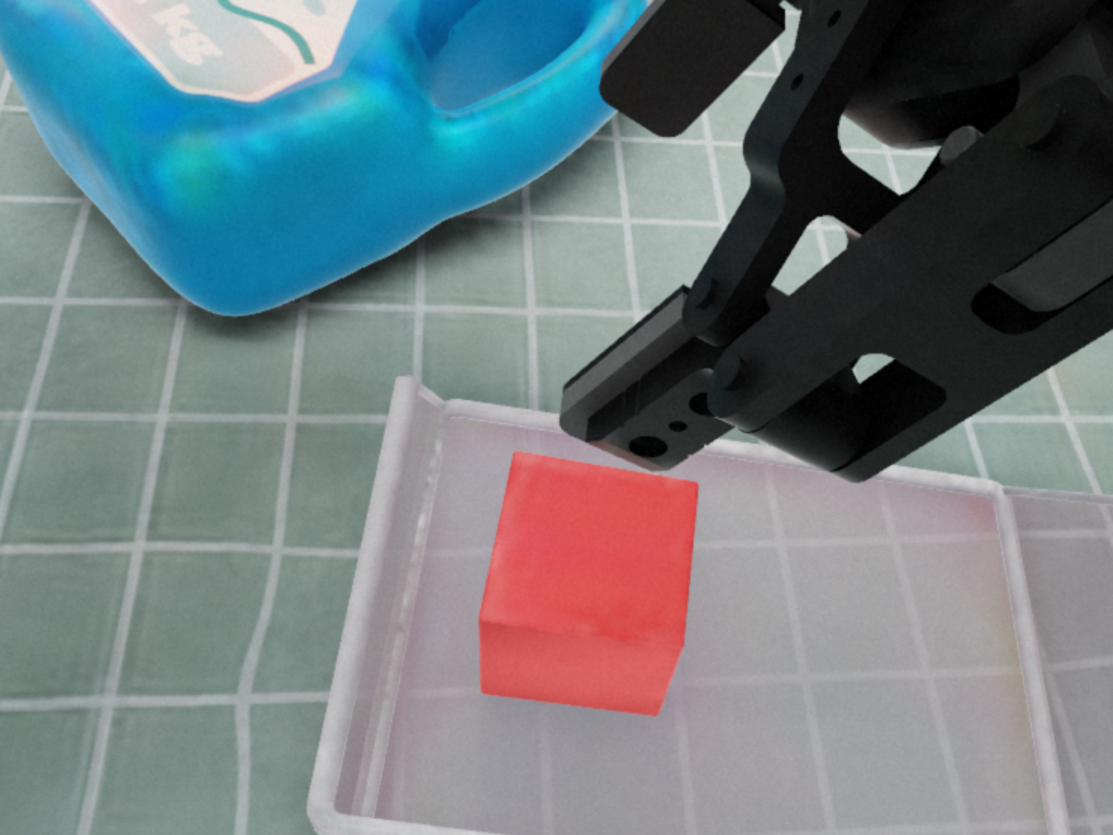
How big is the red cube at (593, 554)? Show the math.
Physical span ≈ 6.7 cm
Edges: (568, 705), (609, 466)
Span in pixels = √((609 - 568)² + (705 - 466)²) = 242 px
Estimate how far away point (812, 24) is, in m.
0.143
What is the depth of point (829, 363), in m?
0.127
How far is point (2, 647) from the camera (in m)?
0.286
